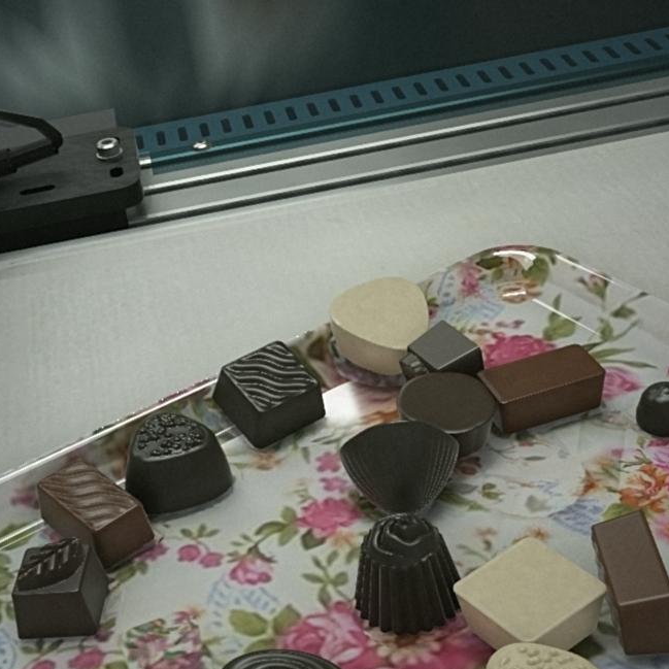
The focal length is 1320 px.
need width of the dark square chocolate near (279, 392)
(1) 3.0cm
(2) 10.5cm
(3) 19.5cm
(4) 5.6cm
(1)
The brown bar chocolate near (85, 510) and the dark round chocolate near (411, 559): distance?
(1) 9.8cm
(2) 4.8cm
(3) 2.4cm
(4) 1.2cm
(1)
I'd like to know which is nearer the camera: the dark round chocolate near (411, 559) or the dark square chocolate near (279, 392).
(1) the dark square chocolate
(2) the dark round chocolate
(2)
